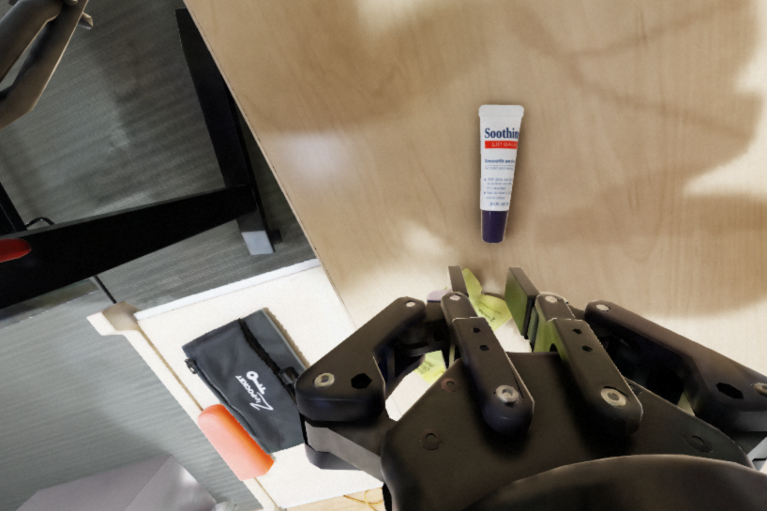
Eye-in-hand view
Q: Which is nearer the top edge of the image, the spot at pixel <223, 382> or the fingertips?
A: the fingertips
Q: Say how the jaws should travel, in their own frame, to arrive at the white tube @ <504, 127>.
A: 0.016m to the right, 0.083m up and 0.046m forward
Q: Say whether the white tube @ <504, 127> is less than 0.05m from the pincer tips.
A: nope
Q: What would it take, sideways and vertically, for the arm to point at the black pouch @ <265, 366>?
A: 0.210m to the left and 0.153m down
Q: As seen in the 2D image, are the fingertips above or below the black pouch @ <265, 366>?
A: above
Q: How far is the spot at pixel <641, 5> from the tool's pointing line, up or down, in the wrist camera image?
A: 0.146m up
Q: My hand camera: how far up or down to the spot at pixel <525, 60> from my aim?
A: 0.120m up
